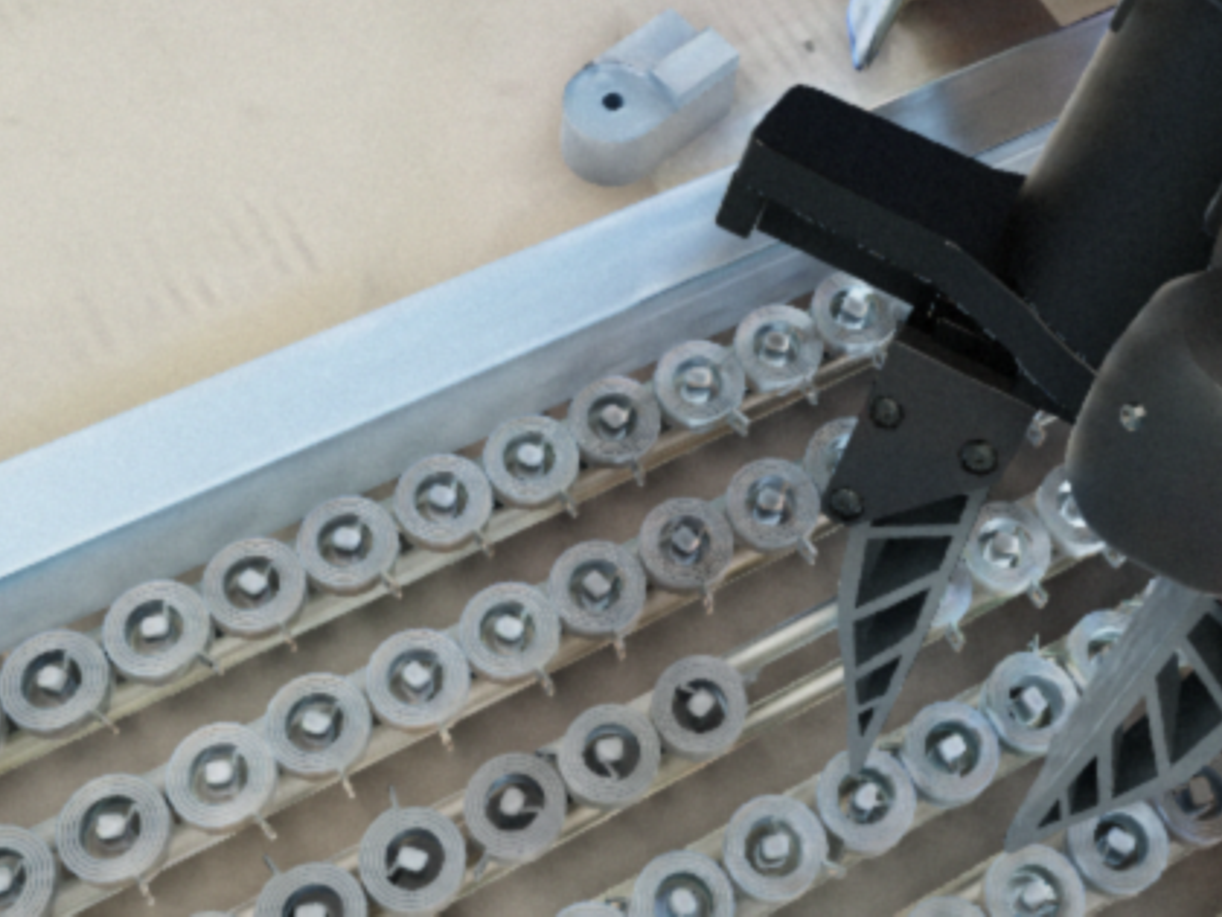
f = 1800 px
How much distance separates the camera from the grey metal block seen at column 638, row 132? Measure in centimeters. 46.3
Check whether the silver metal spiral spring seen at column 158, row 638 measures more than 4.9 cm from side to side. No
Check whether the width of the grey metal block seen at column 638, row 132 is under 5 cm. Yes
